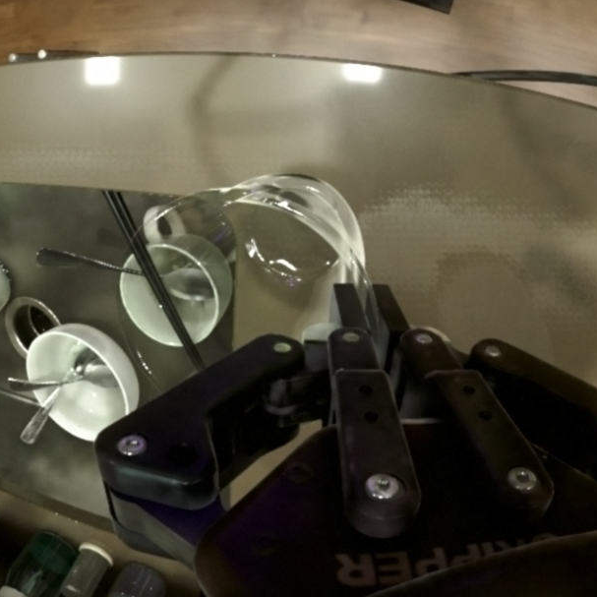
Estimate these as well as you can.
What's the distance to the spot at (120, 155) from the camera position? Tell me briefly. 11.9 inches.
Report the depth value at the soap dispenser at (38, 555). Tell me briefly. I'd say 18.8 inches.
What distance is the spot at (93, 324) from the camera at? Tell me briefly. Approximately 23.8 inches.
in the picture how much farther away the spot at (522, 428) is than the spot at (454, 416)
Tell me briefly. The spot at (522, 428) is 1.2 inches farther back.
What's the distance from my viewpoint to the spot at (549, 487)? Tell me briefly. The depth is 2.8 inches.
